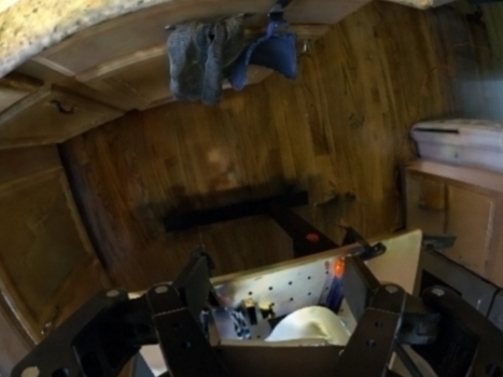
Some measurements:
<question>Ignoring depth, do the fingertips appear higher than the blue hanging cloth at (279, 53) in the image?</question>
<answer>no</answer>
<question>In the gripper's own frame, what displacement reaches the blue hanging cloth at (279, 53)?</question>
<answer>1.0 cm to the right, 27.2 cm up, 34.8 cm forward</answer>
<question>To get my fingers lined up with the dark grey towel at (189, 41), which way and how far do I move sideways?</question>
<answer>11.1 cm to the left</answer>
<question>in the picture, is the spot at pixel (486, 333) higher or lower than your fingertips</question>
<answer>lower</answer>
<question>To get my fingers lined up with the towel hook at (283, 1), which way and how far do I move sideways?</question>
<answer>1.2 cm to the right</answer>
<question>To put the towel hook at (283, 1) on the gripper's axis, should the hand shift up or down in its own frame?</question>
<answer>up</answer>
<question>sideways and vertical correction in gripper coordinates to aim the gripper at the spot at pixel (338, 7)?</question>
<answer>9.7 cm to the right, 30.6 cm up</answer>
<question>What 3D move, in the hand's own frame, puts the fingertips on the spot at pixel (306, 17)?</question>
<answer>5.2 cm to the right, 30.2 cm up, 25.6 cm forward</answer>
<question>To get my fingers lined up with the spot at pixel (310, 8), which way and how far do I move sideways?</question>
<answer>5.3 cm to the right</answer>
